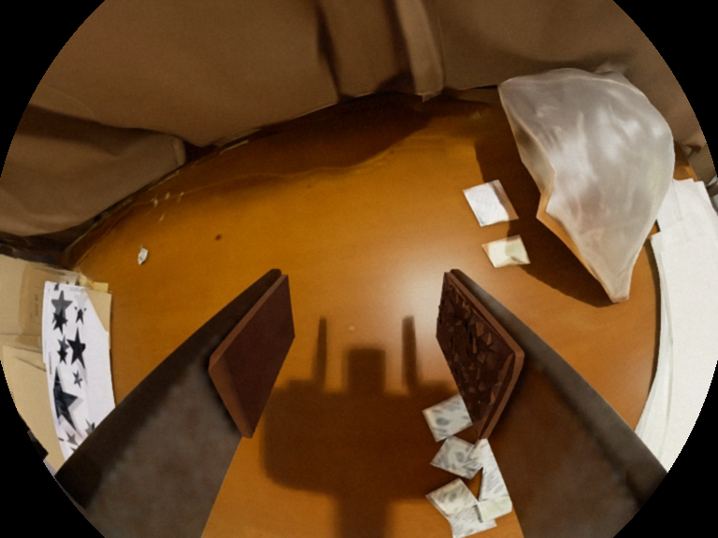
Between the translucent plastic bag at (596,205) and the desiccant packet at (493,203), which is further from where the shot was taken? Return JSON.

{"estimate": "desiccant packet"}

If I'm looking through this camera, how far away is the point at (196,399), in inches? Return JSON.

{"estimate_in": 1.3}

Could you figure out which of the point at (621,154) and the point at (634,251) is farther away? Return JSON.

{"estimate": "point at (634,251)"}

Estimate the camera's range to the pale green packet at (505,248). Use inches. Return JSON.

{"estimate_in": 6.8}

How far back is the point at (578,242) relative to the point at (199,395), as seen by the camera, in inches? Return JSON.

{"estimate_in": 3.0}

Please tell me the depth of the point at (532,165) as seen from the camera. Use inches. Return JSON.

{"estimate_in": 5.7}

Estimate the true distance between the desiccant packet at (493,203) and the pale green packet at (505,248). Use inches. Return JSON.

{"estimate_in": 1.6}

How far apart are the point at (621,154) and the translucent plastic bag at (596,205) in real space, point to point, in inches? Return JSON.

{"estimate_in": 1.6}

